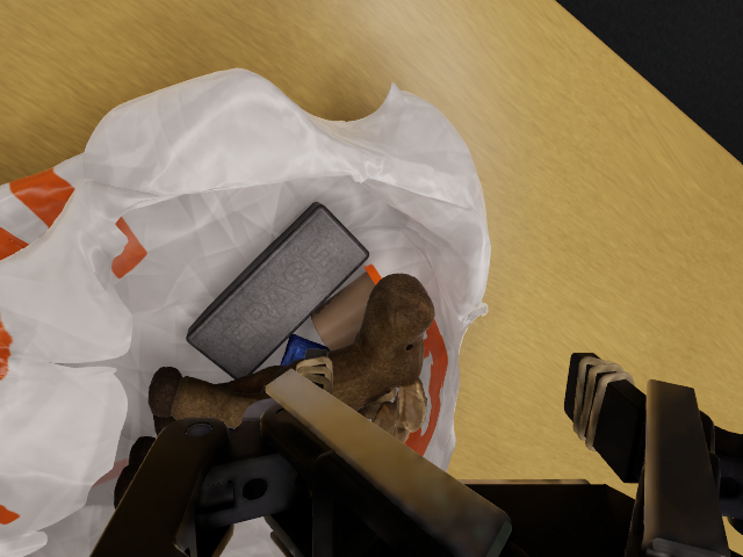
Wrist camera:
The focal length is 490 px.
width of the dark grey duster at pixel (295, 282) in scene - 5.3 cm.
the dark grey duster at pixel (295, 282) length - 12.3 cm.
